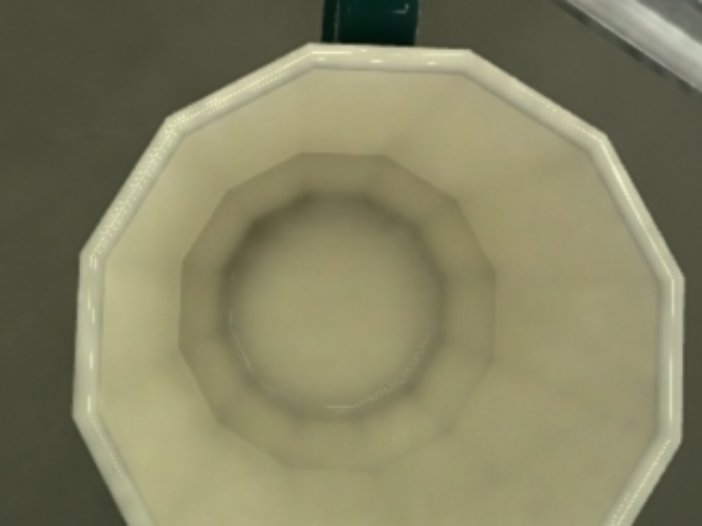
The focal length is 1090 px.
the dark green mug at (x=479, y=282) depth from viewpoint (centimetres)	24.0
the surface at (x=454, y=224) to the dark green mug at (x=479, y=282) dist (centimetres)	1.4
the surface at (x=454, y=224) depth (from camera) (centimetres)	23.9
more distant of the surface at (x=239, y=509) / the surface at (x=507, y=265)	surface at (x=507, y=265)
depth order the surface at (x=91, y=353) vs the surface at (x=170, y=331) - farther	surface at (x=170, y=331)
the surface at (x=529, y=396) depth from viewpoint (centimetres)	20.4
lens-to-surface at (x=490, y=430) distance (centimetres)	21.2
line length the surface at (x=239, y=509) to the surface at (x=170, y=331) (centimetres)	4.6
